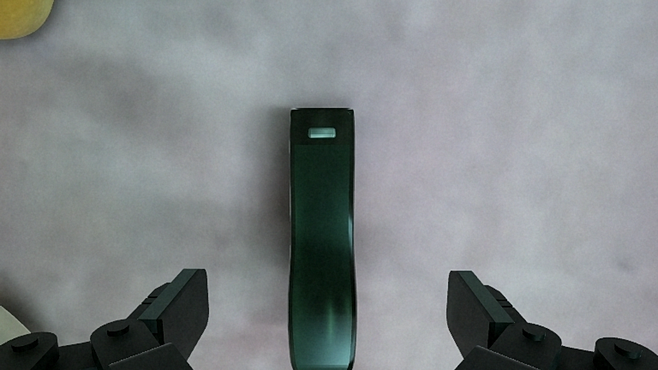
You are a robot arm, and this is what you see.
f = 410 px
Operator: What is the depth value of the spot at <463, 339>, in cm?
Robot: 12.6cm
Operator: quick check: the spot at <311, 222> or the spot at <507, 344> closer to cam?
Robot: the spot at <507, 344>
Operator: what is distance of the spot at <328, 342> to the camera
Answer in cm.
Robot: 16.3cm
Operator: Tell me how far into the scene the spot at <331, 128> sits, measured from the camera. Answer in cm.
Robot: 15.8cm
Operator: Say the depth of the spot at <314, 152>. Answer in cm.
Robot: 15.8cm
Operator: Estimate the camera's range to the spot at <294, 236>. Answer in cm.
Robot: 15.9cm
